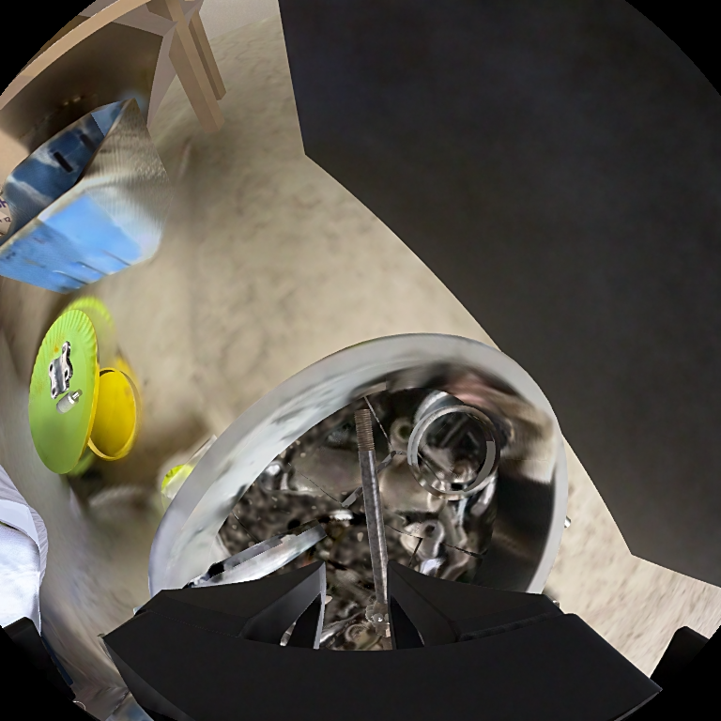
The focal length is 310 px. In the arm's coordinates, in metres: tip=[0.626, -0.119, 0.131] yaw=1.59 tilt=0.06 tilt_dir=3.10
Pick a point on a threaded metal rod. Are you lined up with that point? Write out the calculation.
Threaded metal rod: at (377, 548)
Where the gripper would land: (357, 522)
Error right in the picture ≈ 0.012 m
Error up in the picture ≈ -0.012 m
Picture right, in the arm's axes = (cos(yaw), sin(yaw)) = (cos(1.59), sin(1.59)) = (-0.019, 1.000)
Picture up, in the arm's axes = (-sin(yaw), cos(yaw)) = (-1.000, -0.019)
Move = error right × picture right + error up × picture up = 0.012 × (-0.019, 1.000) + (-0.012) × (-1.000, -0.019) = (0.012, 0.012) m
New position = tip + move = (0.626, -0.119) + (0.012, 0.012) = (0.638, -0.107) m
Length of the move = √(0.012² + 0.012²) = 0.017 m
Lined up (within 0.02 m)? 0.017 < 0.02, so yes
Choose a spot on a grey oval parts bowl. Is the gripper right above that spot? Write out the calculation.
Grey oval parts bowl: at (496, 390)
Where the gripper would land: (357, 522)
Error right in the picture ≈ 0.072 m
Error up in the picture ≈ 0.075 m
Picture right, in the arm's axes = (cos(yaw), sin(yaw)) = (cos(1.59), sin(1.59)) = (-0.019, 1.000)
Picture up, in the arm's axes = (-sin(yaw), cos(yaw)) = (-1.000, -0.019)
Move = error right × picture right + error up × picture up = 0.072 × (-0.019, 1.000) + 0.075 × (-1.000, -0.019) = (-0.076, 0.071) m
New position = tip + move = (0.626, -0.119) + (-0.076, 0.071) = (0.550, -0.048) m
Length of the move = √((-0.076)² + 0.071²) = 0.104 m
Lined up (within 0.02 m)? 0.104 ≥ 0.02, so no
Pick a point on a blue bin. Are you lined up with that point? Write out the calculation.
Blue bin: at (96, 195)
Where the gripper would land: (357, 522)
Error right in the picture ≈ -0.203 m
Error up in the picture ≈ 0.216 m
Picture right, in the arm's axes = (cos(yaw), sin(yaw)) = (cos(1.59), sin(1.59)) = (-0.019, 1.000)
Picture up, in the arm's axes = (-sin(yaw), cos(yaw)) = (-1.000, -0.019)
Move = error right × picture right + error up × picture up = -0.203 × (-0.019, 1.000) + 0.216 × (-1.000, -0.019) = (-0.212, -0.207) m
New position = tip + move = (0.626, -0.119) + (-0.212, -0.207) = (0.414, -0.326) m
Length of the move = √((-0.212)² + (-0.207)²) = 0.296 m
Lined up (within 0.02 m)? 0.296 ≥ 0.02, so no
